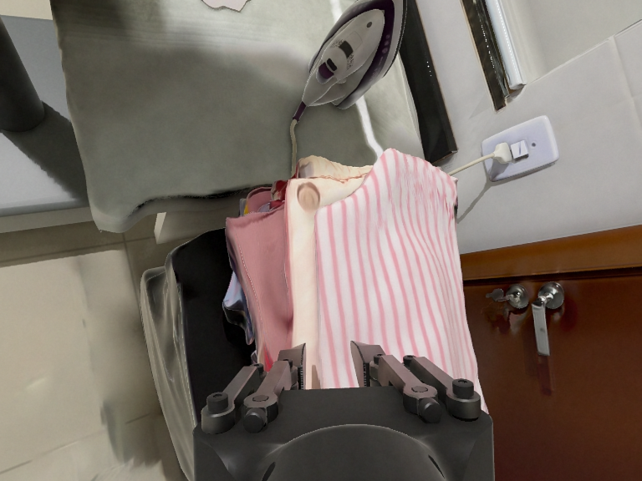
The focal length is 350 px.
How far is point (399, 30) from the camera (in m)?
0.478
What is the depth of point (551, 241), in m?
0.569
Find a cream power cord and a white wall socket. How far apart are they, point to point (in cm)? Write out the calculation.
Cream power cord: at (500, 152), depth ~ 58.7 cm
White wall socket: at (537, 156), depth ~ 56.3 cm
Offset across the image ~ 5.0 cm
Depth offset = 58.7 - 56.3 = 2.4 cm
Straight-line distance = sqrt(offset across the image**2 + depth offset**2) = sqrt(5.0**2 + 2.4**2) = 5.5 cm
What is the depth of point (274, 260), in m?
0.266
